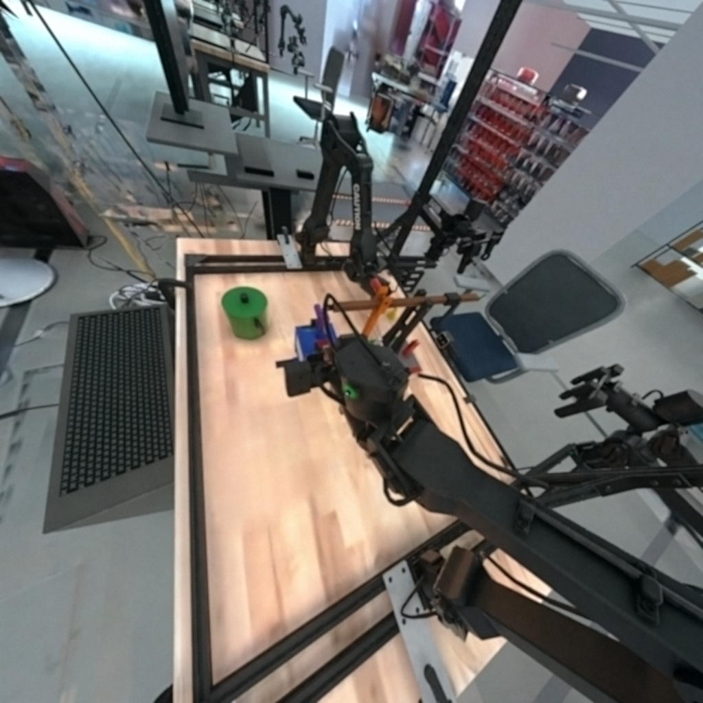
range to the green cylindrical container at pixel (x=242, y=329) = 55.2 cm
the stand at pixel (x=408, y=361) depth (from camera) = 68.3 cm
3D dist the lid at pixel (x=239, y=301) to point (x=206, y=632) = 58.0 cm
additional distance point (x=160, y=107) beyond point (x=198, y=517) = 61.1 cm
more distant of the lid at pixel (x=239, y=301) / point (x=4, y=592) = point (x=4, y=592)
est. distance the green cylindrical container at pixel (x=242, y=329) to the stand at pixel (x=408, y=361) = 49.0 cm
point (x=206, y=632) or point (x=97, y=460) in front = point (x=206, y=632)
